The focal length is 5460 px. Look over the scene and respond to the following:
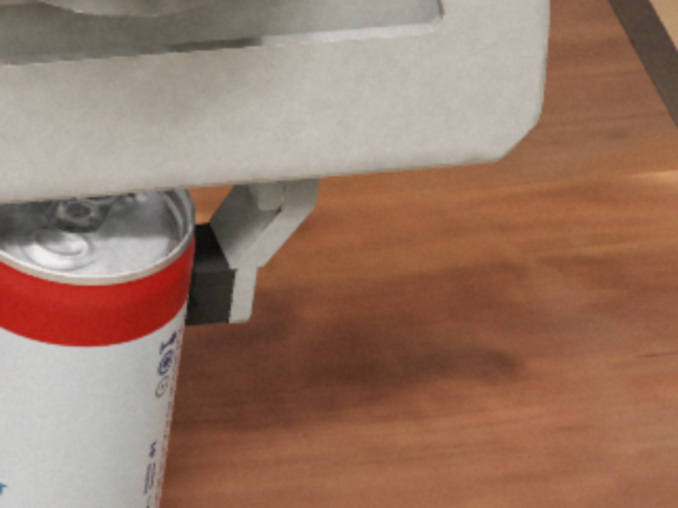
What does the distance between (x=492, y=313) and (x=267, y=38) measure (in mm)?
191

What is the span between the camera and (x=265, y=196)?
121.0 cm

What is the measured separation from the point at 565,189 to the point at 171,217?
0.654 feet

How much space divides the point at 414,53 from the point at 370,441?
147mm

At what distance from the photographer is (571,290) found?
1359 millimetres

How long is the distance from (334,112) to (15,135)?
0.237ft

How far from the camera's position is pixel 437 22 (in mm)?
1186

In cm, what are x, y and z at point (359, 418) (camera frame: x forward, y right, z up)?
(131.1, 0.5, -4.0)

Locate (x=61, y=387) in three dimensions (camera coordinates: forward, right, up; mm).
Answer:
(1205, -61, -29)

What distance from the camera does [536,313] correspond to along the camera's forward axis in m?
1.350

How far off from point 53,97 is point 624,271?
244 mm

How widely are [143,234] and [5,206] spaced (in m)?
0.031

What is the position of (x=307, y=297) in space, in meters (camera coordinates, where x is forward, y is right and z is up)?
(1.346, -0.008, -0.011)

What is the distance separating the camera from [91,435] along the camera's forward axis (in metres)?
1.215

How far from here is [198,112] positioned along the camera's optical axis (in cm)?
117.9

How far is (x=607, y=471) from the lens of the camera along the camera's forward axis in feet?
4.282

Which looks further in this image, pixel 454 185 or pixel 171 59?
pixel 454 185

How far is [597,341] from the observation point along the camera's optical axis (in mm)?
1344

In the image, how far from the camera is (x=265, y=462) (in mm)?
1294

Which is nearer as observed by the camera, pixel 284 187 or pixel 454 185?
pixel 284 187
